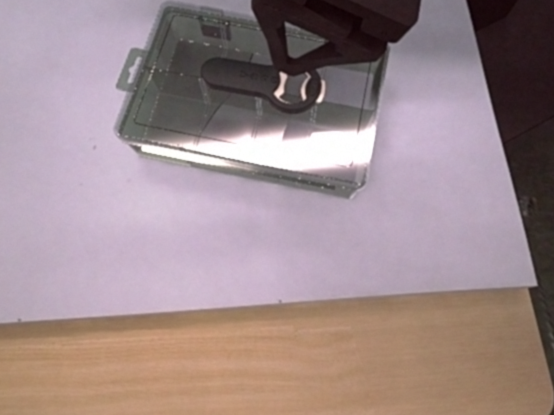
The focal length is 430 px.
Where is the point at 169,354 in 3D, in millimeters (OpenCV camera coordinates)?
(-85, 116, 346)

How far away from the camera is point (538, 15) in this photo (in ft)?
2.875

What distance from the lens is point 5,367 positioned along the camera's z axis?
1.134ft

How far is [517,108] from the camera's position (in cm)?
81.4

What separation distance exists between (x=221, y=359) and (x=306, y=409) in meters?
0.076

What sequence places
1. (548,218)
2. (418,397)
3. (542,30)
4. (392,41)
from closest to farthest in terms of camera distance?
(392,41), (418,397), (542,30), (548,218)

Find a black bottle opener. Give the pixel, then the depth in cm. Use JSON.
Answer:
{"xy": [260, 75], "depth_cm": 33.1}

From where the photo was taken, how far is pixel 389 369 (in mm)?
339

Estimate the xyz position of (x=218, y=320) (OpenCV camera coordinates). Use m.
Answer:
(-0.047, 0.091, 0.353)

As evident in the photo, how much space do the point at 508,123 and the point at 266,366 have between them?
2.314ft

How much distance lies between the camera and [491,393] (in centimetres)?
33.3

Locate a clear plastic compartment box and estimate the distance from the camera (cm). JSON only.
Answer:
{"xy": [339, 164], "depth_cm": 31.8}

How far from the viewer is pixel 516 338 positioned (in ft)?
1.128

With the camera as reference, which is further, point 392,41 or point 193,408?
point 193,408

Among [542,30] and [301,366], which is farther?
[542,30]

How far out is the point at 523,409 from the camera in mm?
329

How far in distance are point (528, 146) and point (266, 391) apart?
1.005m

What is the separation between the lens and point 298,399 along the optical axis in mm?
334

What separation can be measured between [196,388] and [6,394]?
0.146m
